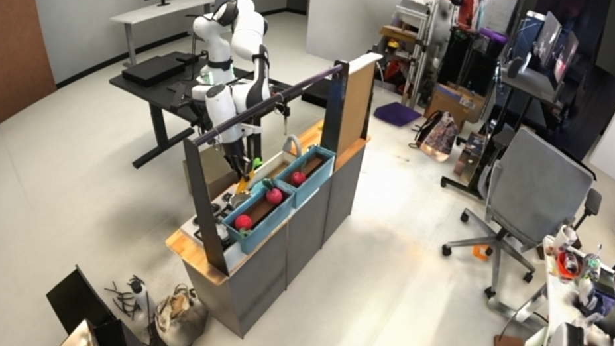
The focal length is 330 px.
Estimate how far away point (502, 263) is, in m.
1.91
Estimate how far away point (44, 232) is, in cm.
167.3
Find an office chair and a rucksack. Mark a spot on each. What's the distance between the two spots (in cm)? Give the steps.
Office chair: at (522, 191), depth ~ 135.7 cm
Rucksack: at (436, 144), depth ~ 251.5 cm
Difference in the image plane ~ 43.4 cm
Depth difference = 251.5 - 135.7 = 115.8 cm
Distance = sqrt(difference in the image plane**2 + depth difference**2) = sqrt(43.4**2 + 115.8**2) = 123.7 cm
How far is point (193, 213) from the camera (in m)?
1.95
